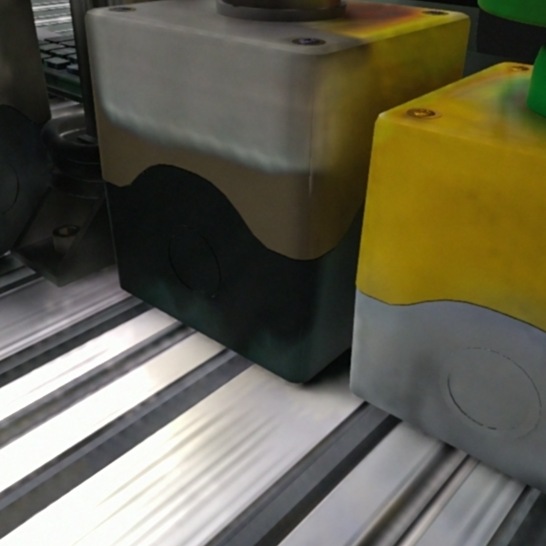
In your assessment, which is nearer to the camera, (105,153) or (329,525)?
(329,525)

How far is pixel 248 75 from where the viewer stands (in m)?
0.126

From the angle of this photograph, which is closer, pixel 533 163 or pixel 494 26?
pixel 533 163

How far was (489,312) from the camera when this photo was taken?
12.0cm

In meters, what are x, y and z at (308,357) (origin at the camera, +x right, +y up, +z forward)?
(0.009, -0.020, 0.153)

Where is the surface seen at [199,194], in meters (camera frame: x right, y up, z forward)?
(-0.018, 0.019, 0.150)

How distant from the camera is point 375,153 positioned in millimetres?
123

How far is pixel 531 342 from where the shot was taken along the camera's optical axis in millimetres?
116

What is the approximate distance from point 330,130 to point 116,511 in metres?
0.087

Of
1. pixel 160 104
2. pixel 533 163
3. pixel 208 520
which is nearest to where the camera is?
pixel 533 163

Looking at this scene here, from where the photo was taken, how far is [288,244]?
0.137 meters

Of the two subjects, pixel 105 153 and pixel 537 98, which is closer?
pixel 537 98

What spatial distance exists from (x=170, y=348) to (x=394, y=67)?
0.301 feet

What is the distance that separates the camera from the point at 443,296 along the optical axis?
0.408 feet

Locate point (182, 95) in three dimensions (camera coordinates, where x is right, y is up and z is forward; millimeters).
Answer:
(-20, 40, 141)

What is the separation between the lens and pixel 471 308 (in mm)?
122

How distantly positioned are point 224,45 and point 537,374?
0.292 ft

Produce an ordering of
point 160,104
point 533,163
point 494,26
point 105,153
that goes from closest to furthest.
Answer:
1. point 533,163
2. point 160,104
3. point 105,153
4. point 494,26

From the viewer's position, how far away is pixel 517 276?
113 millimetres

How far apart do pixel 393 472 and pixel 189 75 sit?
0.317ft

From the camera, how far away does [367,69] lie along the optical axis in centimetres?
12.8

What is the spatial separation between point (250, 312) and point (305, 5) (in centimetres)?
7.3
